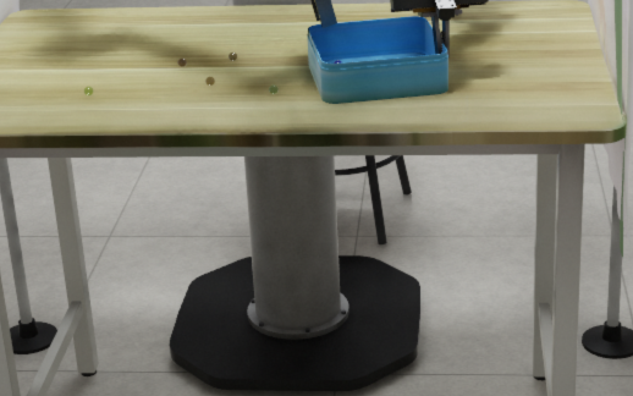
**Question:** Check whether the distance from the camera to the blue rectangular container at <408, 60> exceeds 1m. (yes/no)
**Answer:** yes

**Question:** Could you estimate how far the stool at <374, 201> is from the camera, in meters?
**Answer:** 3.17m

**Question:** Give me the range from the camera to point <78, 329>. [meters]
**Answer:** 2.70m

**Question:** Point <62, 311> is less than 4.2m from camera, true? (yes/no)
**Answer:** yes

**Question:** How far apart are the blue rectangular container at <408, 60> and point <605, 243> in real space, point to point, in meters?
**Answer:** 1.31m

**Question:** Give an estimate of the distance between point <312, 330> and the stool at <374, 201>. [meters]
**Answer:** 0.49m

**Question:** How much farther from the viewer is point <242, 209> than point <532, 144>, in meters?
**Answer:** 1.46m

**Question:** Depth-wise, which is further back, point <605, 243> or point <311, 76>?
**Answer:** point <605, 243>

